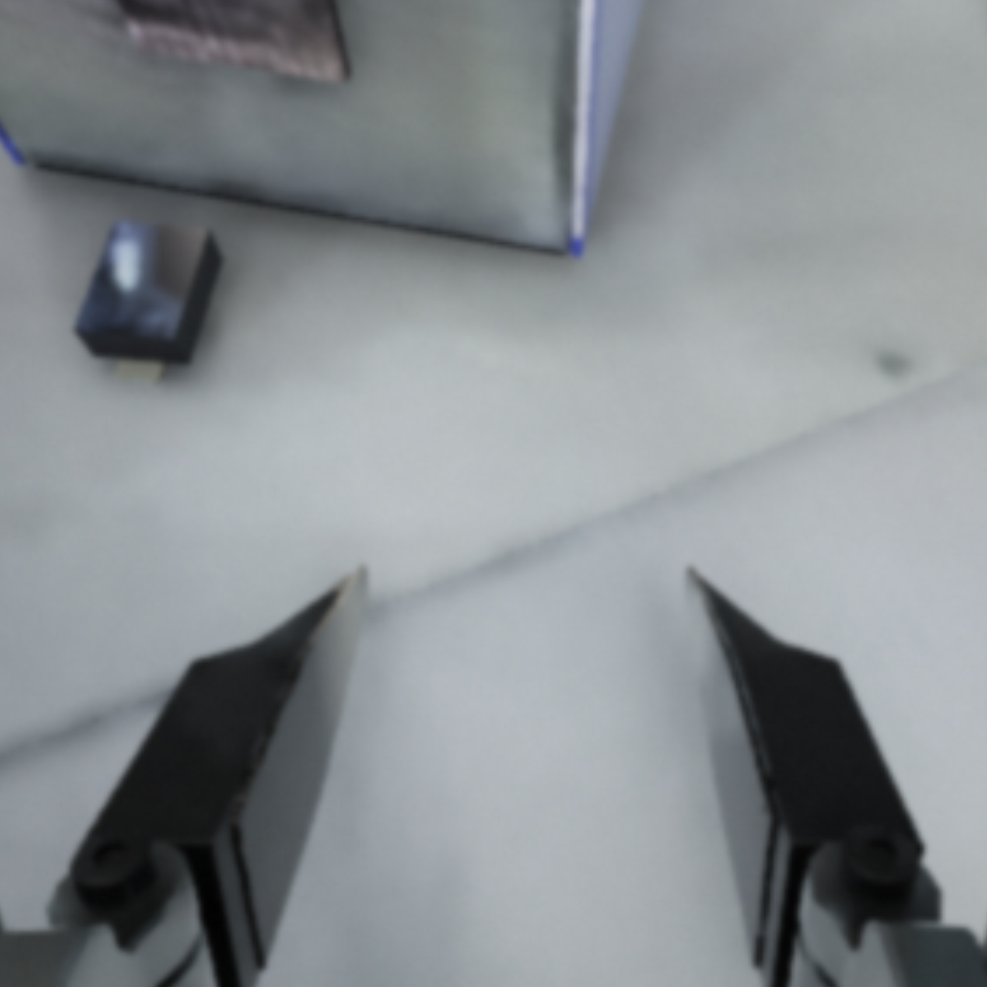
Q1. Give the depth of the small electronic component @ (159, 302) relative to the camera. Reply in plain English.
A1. About 18.1 cm.

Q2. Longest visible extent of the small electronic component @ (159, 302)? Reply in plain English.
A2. It measures roughly 3.2 cm.

